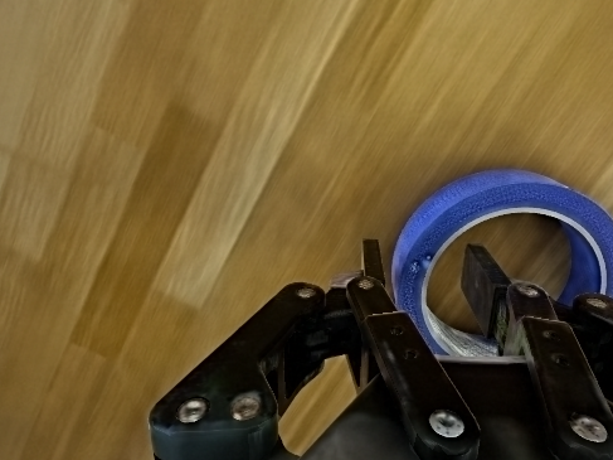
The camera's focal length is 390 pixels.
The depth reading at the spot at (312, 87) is 16.7 centimeters.
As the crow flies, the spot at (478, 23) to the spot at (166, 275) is 18.8 centimeters.
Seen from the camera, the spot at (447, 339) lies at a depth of 18.7 centimeters.
